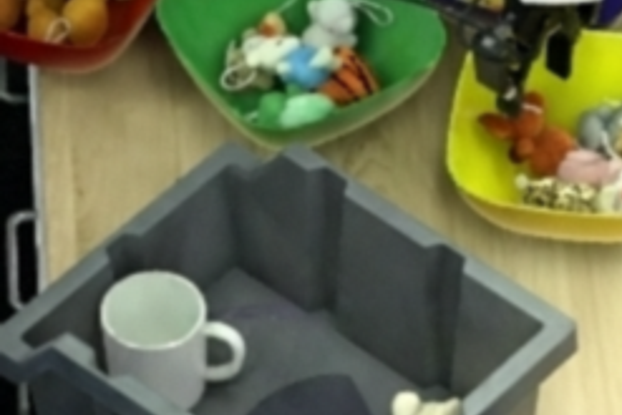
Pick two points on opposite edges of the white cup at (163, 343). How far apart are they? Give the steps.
Physical span ≈ 10.5 cm
Edge pixels: (111, 287), (203, 386)
Span in pixels = √((203 - 111)² + (386 - 287)²) = 135 px
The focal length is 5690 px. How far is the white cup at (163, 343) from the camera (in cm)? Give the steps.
Distance = focal length · physical span / span in pixels = 5690 · 10.5 / 135 = 442.6 cm
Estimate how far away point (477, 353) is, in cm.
430.3
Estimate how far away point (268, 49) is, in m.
4.55
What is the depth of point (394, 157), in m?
4.56
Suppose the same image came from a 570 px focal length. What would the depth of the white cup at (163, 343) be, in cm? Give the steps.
Distance = focal length · physical span / span in pixels = 570 · 10.5 / 135 = 44.3 cm
